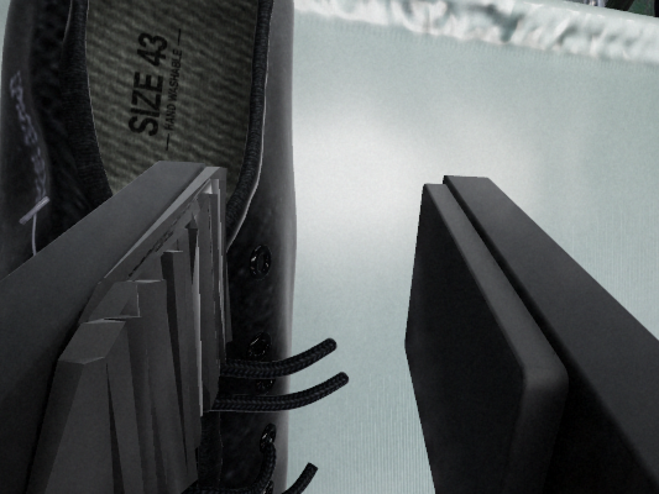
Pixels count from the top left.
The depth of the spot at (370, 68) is 248 millimeters.
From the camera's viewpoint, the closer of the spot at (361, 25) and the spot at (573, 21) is the spot at (361, 25).
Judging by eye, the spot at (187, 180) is 69 millimeters from the camera.
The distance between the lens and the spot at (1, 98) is 131 millimeters.
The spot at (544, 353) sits 38 millimeters from the camera.
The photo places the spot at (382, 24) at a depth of 250 millimeters.
